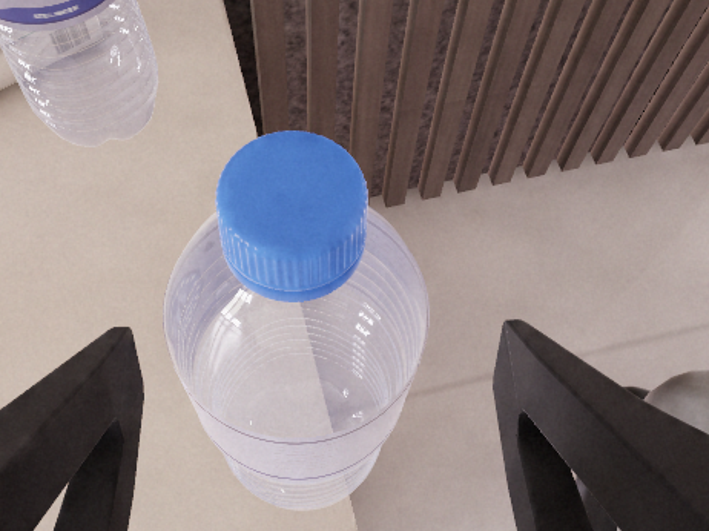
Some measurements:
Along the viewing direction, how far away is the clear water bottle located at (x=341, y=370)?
The clear water bottle located at (x=341, y=370) sits 16.1 cm from the camera.
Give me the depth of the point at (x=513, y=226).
In this image, the depth of the point at (x=513, y=226) is roughly 70.1 cm.
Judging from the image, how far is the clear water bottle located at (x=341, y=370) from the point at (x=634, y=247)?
As the crow flies, the clear water bottle located at (x=341, y=370) to the point at (x=634, y=247) is 59.7 cm.
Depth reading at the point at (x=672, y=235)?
The point at (x=672, y=235) is at a depth of 70.5 cm.
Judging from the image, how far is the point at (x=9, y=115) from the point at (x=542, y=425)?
As the crow flies, the point at (x=9, y=115) to the point at (x=542, y=425) is 36.1 cm.
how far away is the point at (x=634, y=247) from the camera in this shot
Looking through the camera, the point at (x=634, y=247) is about 69.7 cm away.
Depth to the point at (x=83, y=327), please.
The point at (x=83, y=327) lies at roughly 33.1 cm from the camera.
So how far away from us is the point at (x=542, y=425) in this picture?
The camera is separated from the point at (x=542, y=425) by 9.7 cm.
